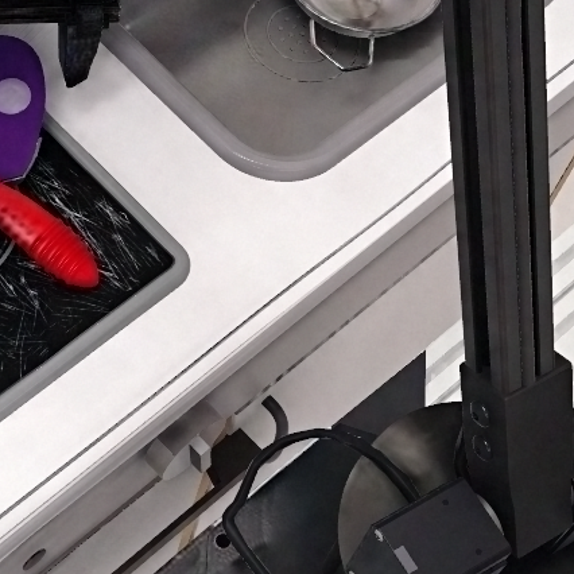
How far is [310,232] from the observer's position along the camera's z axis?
2.591 ft

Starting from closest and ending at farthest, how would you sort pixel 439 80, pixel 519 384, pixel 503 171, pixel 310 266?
pixel 503 171 → pixel 519 384 → pixel 310 266 → pixel 439 80

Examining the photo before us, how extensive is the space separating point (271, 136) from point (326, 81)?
0.051m

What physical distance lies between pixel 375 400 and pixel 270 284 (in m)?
0.106

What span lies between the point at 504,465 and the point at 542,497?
0.078 feet

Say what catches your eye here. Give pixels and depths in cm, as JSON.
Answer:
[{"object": "oven knob", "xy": [171, 445], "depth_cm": 76.7}, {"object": "purple toy eggplant", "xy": [3, 61], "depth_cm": 78.1}]

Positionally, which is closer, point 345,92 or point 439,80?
point 439,80

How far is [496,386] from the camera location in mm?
496

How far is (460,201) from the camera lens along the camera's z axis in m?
0.470

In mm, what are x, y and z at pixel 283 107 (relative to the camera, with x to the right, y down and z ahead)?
(-2, -97, 889)

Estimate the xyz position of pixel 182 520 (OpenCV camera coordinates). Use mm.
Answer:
(-54, 121, 854)

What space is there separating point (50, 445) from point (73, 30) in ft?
0.616

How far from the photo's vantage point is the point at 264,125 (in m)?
0.881

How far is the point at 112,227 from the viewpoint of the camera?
76.7 centimetres

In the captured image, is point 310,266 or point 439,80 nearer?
point 310,266

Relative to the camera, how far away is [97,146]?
31.20 inches

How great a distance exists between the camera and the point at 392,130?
2.717ft

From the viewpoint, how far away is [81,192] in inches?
30.46
